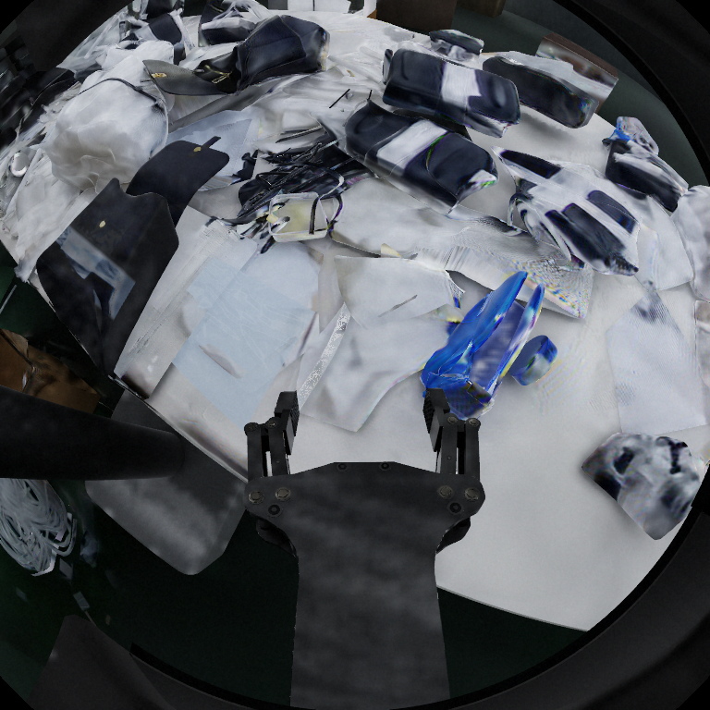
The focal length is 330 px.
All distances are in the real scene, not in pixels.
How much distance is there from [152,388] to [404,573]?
437 millimetres

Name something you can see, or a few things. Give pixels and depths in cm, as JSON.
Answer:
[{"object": "black handbag", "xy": [98, 247], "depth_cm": 37.5}, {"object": "wrapped black bag", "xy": [381, 140], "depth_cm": 48.1}, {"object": "pale blue sheet", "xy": [242, 311], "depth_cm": 44.1}, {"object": "dark leather-like pouch", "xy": [290, 48], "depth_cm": 48.3}]

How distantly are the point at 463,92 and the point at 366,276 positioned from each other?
1.312ft

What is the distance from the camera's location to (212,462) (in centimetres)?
78.4

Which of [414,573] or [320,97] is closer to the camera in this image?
[414,573]

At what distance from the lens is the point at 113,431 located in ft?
1.623

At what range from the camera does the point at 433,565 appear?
3.43 inches

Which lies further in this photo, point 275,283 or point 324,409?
point 275,283

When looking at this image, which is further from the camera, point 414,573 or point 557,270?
point 557,270

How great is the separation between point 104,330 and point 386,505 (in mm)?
462

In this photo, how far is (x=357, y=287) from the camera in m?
0.441

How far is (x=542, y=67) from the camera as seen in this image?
2.752ft

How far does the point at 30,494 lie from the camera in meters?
0.841

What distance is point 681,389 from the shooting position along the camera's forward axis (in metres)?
0.454

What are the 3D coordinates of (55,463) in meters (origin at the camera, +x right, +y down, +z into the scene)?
(-0.443, 0.160, 0.325)

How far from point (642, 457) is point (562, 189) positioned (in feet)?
1.655

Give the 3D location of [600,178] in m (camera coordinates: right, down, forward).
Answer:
(0.663, -0.475, 0.627)

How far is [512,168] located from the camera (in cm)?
51.9
